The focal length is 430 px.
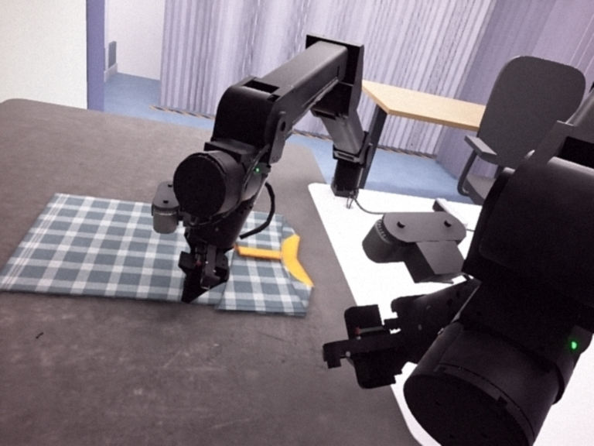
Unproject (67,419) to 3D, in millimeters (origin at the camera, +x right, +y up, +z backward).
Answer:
(-214, -183, -406)

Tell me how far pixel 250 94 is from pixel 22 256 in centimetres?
38.5

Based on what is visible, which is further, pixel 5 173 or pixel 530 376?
pixel 5 173

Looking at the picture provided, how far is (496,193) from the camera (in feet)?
0.71

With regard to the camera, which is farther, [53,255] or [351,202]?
[351,202]

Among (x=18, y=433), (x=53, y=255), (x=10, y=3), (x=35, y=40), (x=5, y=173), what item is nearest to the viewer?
(x=18, y=433)

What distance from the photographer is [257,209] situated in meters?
0.86

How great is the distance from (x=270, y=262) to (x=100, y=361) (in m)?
0.29

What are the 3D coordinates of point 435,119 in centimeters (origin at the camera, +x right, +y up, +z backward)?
(71.7, 53.6, -225.2)

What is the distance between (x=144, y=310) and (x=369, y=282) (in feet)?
1.16

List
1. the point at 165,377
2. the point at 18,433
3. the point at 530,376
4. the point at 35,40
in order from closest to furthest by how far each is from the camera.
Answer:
the point at 530,376
the point at 18,433
the point at 165,377
the point at 35,40

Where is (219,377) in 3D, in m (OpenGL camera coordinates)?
(-0.087, -0.173, -0.485)

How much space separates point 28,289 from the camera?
0.53 meters

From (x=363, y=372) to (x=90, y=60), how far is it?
5.988 feet

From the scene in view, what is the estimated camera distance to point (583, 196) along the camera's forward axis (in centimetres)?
18.8

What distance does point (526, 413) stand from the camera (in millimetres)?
191

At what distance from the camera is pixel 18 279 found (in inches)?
21.34

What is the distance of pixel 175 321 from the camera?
1.787 feet

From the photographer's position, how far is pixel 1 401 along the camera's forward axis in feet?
1.33

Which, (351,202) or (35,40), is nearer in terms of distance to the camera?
(351,202)

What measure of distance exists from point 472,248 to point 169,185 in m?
0.37

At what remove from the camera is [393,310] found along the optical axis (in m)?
0.33

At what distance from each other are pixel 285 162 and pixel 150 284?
0.60 metres
